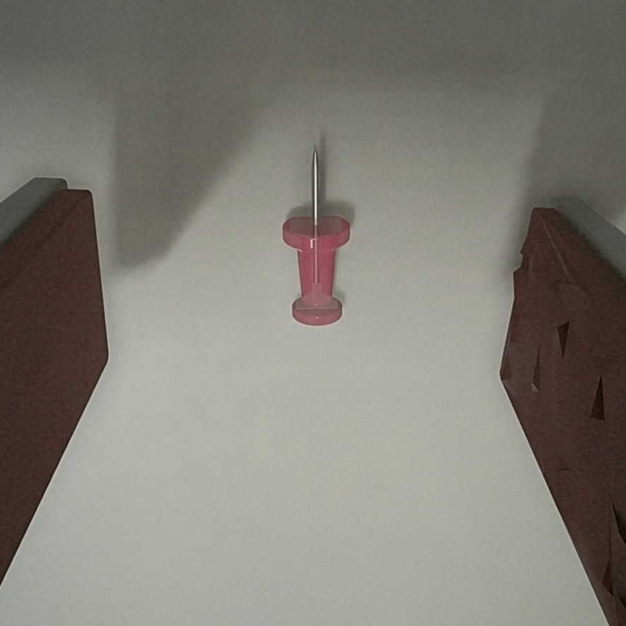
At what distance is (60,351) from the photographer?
0.06 meters

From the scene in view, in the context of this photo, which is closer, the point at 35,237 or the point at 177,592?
the point at 35,237

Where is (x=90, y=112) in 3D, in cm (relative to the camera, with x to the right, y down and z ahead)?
(-2.8, -2.5, 8.7)

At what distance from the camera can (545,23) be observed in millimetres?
84

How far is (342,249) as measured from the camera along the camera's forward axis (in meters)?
0.09

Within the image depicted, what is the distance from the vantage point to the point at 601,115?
0.09 metres

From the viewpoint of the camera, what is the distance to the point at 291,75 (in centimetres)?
8.5

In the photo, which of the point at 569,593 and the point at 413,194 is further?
the point at 569,593

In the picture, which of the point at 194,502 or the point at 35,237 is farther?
the point at 194,502

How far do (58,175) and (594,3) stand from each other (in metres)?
0.07

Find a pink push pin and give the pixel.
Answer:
[310, 231]

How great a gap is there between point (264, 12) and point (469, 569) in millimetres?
90

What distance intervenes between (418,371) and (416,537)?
3.0cm

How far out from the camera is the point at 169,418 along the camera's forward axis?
0.10m

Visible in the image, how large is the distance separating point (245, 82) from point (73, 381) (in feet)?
0.14

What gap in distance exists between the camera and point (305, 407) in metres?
0.10

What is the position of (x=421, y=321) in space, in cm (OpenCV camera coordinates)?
(1.5, 0.1, 9.8)

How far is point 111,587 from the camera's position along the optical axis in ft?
0.38
